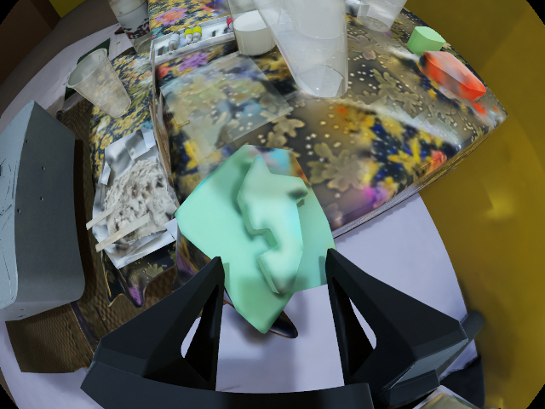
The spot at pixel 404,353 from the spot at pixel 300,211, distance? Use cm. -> It's about 10.9 centimeters.
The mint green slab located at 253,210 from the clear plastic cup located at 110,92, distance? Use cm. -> It's about 33.1 centimeters.
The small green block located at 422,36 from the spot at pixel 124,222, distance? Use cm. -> It's about 42.8 centimeters.
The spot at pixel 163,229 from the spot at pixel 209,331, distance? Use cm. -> It's about 19.3 centimeters.
